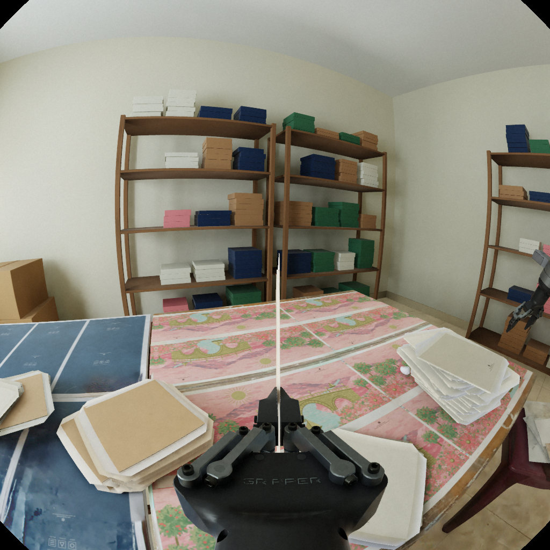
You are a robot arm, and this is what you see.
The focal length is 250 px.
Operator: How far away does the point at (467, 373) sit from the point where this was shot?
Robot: It's 39 cm away.
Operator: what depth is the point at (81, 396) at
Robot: About 43 cm from the camera.
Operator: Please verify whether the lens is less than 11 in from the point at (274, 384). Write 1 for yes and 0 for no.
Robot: 0
